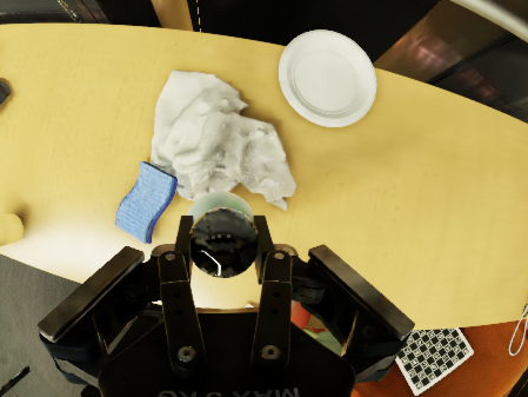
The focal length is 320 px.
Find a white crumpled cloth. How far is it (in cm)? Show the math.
Position in the image: (198, 100)
Opposite edges: (154, 132), (283, 145)
Size in the image = sqrt((283 - 154)^2 + (145 - 132)^2) = 130 px
Physical size: about 19.4 cm
Distance from the camera = focal length * physical size / size in the image = 320 * 19.4 / 130 = 47.8 cm
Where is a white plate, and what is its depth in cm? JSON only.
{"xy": [321, 94], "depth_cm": 48.8}
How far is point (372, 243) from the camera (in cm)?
46.6
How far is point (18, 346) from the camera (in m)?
1.183
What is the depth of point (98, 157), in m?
0.492
